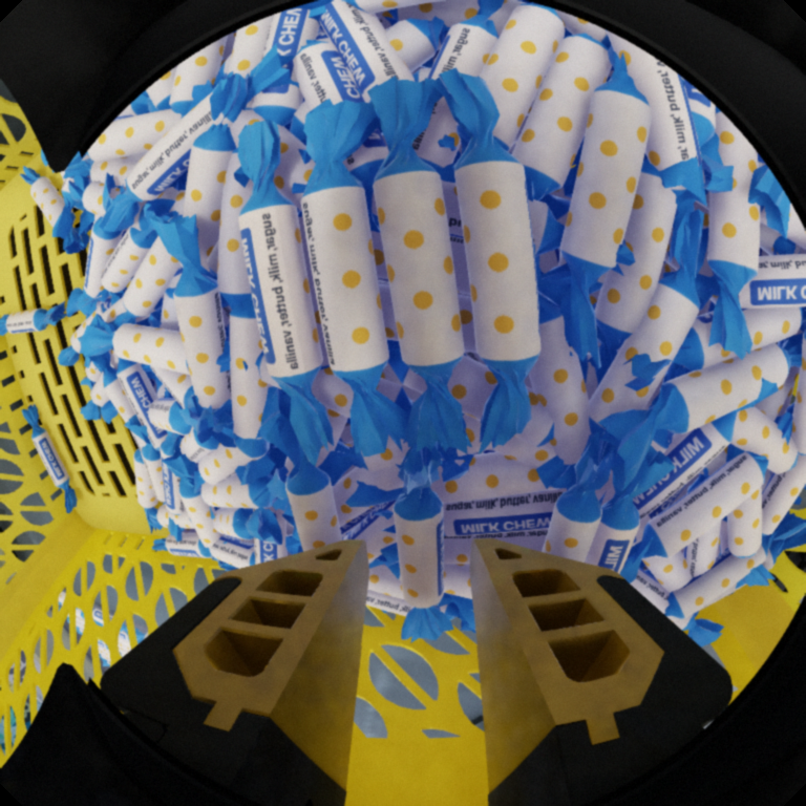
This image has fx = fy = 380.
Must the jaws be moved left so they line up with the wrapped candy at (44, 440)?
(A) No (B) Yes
(B)
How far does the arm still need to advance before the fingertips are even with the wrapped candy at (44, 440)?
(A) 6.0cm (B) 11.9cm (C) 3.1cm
(A)
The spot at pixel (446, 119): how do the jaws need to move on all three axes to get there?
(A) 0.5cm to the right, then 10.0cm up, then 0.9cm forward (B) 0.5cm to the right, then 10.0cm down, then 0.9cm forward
(A)
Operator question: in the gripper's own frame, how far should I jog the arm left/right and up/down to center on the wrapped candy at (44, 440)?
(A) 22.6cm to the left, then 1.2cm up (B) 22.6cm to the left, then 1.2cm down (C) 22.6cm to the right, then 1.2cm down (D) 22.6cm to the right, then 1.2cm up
(B)
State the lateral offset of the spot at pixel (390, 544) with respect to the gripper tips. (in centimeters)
0.8cm to the left
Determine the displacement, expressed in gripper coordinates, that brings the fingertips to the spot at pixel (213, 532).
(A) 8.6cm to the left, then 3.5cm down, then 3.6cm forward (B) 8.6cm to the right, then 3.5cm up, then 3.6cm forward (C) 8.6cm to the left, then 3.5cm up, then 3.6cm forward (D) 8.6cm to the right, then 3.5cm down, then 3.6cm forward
(A)
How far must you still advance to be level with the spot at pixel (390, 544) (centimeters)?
1.3cm
